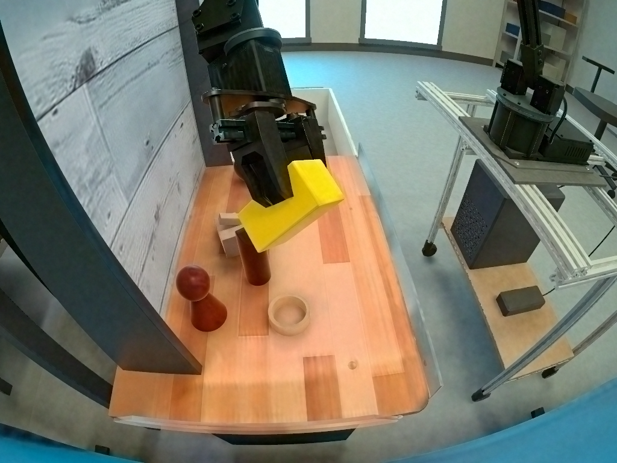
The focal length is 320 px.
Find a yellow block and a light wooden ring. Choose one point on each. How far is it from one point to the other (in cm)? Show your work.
Yellow block: at (314, 193), depth: about 16.9 cm
Light wooden ring: at (276, 327), depth: about 28.0 cm
Gap in the image plane: about 11.2 cm
Depth gap = 28.0 - 16.9 = 11.1 cm
Distance = sqrt(gap in the image plane^2 + depth gap^2) = sqrt(11.2^2 + 11.1^2) = 15.8 cm
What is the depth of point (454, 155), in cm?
77.8
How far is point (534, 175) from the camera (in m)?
0.364
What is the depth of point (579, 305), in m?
0.364
